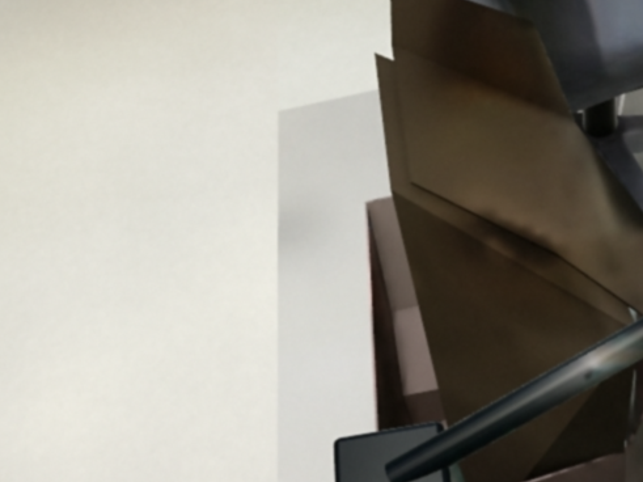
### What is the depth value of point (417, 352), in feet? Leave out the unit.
3.9

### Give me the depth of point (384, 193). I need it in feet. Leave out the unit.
5.0

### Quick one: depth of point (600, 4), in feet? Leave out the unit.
3.0

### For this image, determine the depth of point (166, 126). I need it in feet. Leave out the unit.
5.9

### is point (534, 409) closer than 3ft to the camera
Yes

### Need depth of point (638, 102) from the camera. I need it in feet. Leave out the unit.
4.9

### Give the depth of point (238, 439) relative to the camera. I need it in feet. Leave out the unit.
4.3

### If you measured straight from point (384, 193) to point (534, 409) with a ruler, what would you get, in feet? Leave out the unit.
3.8

